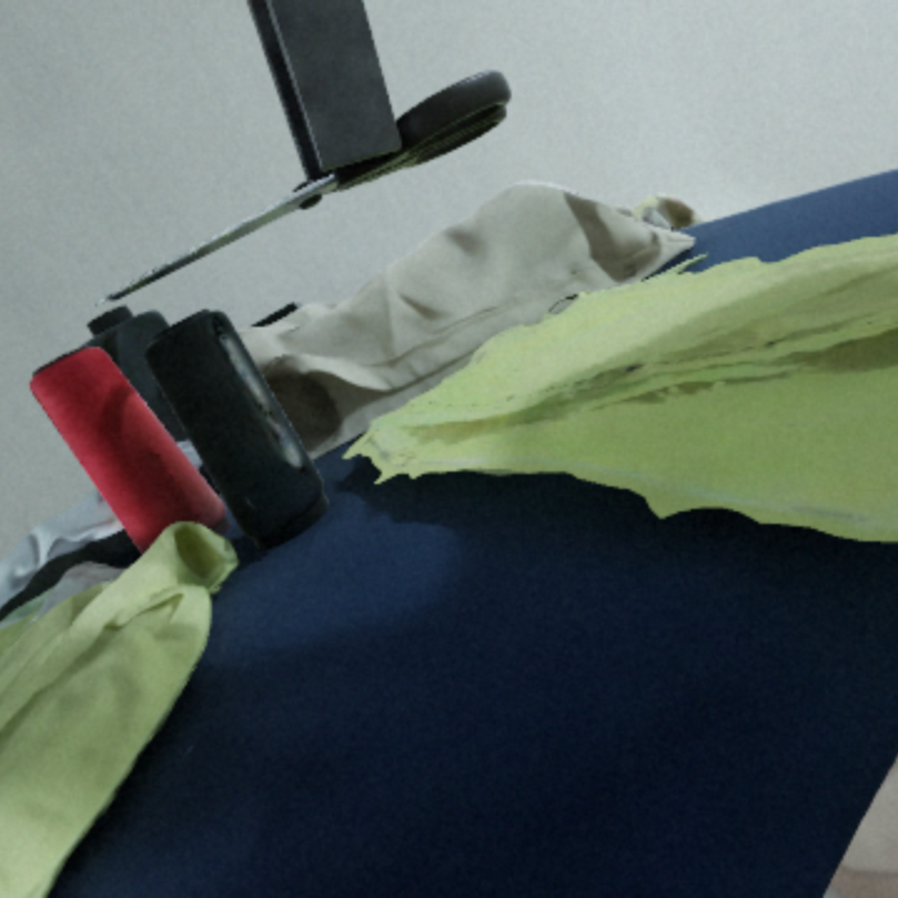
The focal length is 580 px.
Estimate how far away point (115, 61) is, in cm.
73.1
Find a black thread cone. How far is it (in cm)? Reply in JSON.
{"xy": [220, 417], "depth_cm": 28.4}
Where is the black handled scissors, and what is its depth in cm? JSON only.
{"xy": [465, 106], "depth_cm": 20.1}
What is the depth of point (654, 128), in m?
1.031
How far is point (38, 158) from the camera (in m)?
0.717
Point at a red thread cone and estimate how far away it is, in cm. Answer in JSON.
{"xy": [106, 425], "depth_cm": 32.7}
